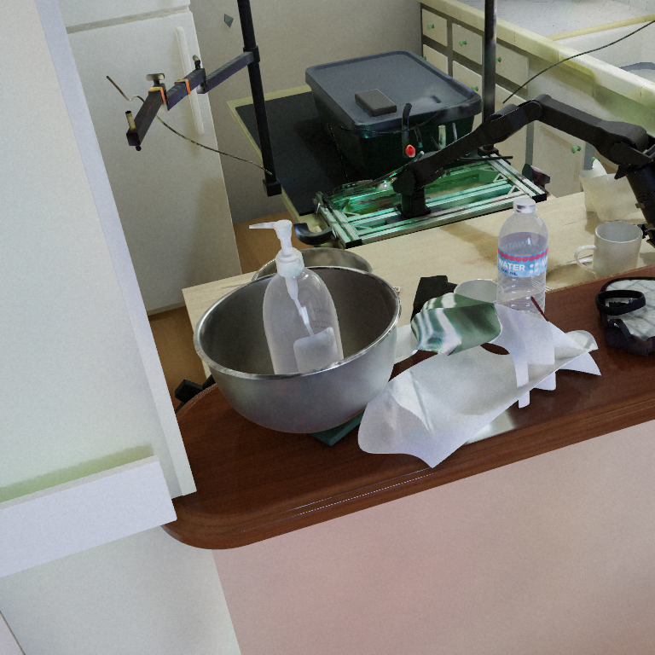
(1) Depth estimate for the striped towel at (414, 411), please.
1: 1.787 metres
2: 0.934 metres
Solution: 2
(2) how far the striped towel at (414, 411) from the white mug at (611, 258)
1: 0.675 metres
2: 1.105 metres
Solution: 1
(3) Find the difference in distance from the camera, the white mug at (611, 258) versus pixel (478, 340).
1: 0.128 metres
2: 0.459 metres
3: 0.300 metres
4: 0.196 metres
Solution: 2
(4) In this picture, how far from the camera is the pump bottle at (315, 326)?
1: 0.897 metres
2: 0.598 metres
Solution: 1
(5) Which one's further back, pixel (432, 476) or pixel (536, 136)?
1: pixel (432, 476)
2: pixel (536, 136)
Solution: 2
(6) Less than 0.61 metres from the camera: is that where pixel (489, 527) is?
1: Yes
2: No
Solution: 2
(7) Could you estimate how far pixel (598, 311) is from the camera?
1: 0.606 metres
2: 1.135 metres
Solution: 2
